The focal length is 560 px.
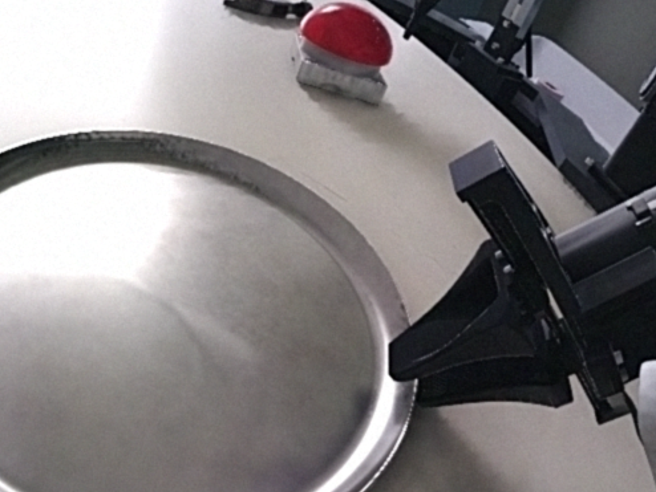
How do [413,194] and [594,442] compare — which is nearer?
[594,442]

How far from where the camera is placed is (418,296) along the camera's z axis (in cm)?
33.3

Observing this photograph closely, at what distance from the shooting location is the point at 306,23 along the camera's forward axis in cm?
49.8

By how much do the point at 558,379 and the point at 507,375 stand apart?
2.5 cm

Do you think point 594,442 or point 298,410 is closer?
point 298,410

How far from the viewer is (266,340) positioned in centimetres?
26.2

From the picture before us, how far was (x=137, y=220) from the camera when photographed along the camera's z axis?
291mm

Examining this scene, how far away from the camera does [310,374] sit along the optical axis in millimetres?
256

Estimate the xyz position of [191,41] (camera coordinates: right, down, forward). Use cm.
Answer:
(-12.2, -19.8, 50.3)

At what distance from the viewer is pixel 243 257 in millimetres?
299

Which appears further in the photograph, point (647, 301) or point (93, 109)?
point (93, 109)

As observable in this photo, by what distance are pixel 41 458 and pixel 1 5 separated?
1.559 ft

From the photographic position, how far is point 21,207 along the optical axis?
26.7 centimetres

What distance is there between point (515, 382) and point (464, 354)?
0.098ft

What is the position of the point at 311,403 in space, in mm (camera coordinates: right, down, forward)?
(-7, 70, 244)

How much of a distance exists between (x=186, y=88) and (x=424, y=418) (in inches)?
12.13

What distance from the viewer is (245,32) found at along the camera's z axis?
56.5 cm
